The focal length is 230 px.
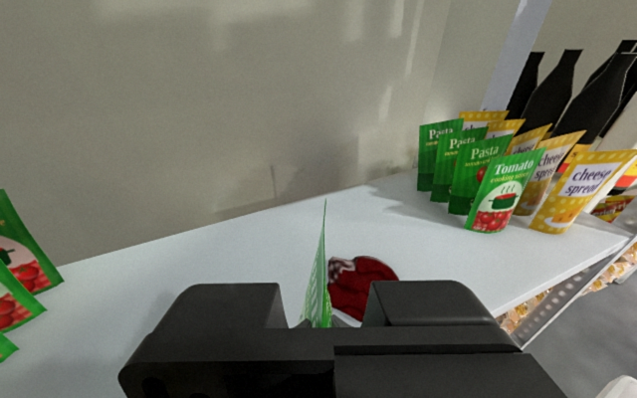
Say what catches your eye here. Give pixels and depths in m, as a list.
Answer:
- green tomato sauce pouch (311, 306): 0.126 m
- yellow pouch (599, 168): 0.346 m

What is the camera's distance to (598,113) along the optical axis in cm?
47.4

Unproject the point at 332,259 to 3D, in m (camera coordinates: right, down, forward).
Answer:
(0.023, 0.097, 0.372)

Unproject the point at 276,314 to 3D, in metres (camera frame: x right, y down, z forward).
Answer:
(-0.008, 0.023, 0.046)

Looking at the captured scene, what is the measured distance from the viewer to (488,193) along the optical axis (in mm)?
377

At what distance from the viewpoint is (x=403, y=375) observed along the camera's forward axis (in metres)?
0.031

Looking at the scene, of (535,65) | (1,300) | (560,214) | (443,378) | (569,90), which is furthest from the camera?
(535,65)

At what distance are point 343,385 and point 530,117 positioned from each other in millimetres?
772

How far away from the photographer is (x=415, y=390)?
0.030 meters

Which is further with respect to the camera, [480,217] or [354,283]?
[480,217]

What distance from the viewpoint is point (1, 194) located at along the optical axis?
0.973 feet

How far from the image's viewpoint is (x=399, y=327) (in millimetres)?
36

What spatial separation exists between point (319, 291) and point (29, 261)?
467mm

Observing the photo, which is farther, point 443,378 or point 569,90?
point 569,90

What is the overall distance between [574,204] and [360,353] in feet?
1.756

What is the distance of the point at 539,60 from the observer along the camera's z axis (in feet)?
1.811

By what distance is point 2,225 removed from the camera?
0.307 metres

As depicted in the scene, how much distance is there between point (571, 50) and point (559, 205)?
365mm
